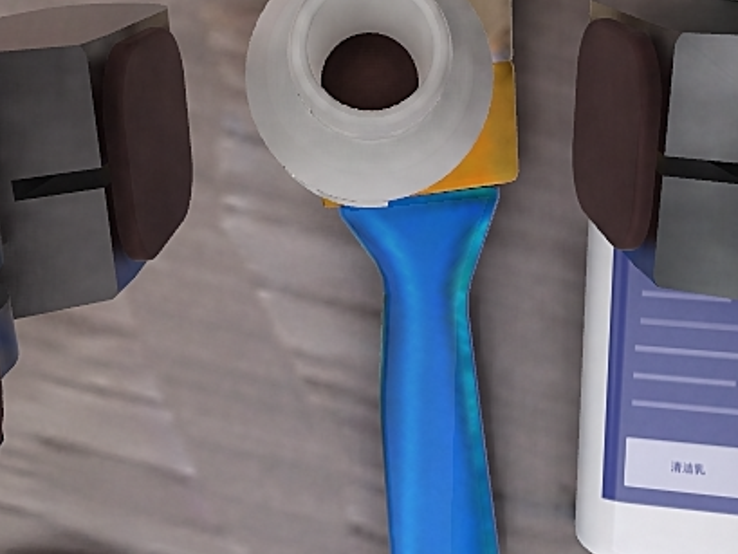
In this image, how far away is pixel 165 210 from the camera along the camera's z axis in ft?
0.429

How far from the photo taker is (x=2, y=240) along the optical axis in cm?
10.9

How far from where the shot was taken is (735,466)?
20.2cm

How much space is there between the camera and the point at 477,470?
8.39 inches

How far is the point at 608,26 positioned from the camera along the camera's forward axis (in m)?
0.124

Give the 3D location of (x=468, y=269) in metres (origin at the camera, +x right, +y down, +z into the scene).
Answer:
(0.023, -0.002, 0.210)

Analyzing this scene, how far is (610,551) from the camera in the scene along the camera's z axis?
0.688ft

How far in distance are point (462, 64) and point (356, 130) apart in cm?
2.4

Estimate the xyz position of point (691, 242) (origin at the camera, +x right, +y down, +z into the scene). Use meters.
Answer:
(0.041, -0.004, 0.114)

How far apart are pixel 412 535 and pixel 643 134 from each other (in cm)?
13.0

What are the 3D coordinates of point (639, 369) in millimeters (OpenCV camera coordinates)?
(61, 21, 204)

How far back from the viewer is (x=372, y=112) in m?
0.114

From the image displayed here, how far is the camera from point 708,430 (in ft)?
0.665

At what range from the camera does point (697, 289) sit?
11.6cm

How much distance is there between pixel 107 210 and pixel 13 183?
0.012m

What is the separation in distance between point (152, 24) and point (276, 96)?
21mm
